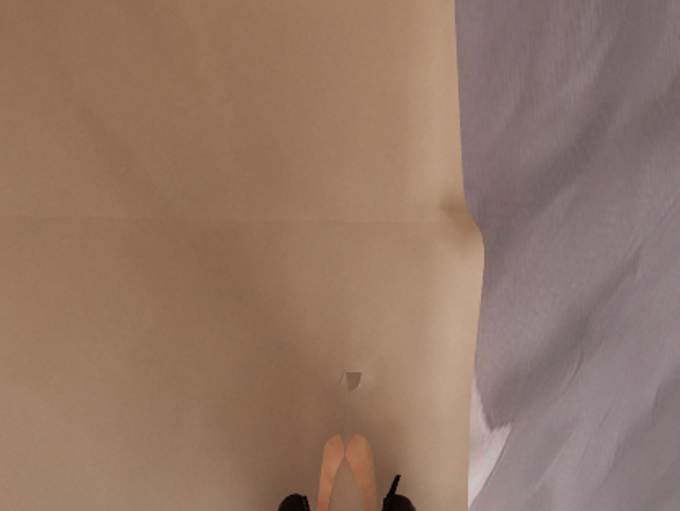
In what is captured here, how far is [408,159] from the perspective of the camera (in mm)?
89

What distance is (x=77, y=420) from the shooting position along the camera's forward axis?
9.5cm

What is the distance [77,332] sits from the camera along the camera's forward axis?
9.2cm

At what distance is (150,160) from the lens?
0.290 feet

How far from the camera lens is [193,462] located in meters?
0.097

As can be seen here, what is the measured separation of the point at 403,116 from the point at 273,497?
0.064 metres

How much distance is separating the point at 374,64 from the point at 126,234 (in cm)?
4.4

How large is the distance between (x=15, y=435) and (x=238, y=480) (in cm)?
3.4

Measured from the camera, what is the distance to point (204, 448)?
0.097 meters

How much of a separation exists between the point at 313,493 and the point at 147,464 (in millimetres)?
27

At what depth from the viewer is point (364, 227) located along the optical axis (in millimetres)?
91

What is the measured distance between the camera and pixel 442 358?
96 millimetres

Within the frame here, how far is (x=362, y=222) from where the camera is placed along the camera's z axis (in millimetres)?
91

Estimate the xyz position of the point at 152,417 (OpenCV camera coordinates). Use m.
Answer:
(-0.029, 0.025, 0.095)

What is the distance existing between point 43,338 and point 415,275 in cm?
5.6

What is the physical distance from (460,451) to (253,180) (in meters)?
0.057

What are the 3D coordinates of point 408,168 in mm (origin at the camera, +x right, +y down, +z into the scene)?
(10, -13, 89)

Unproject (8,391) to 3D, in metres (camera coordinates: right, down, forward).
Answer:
(-0.050, 0.020, 0.094)
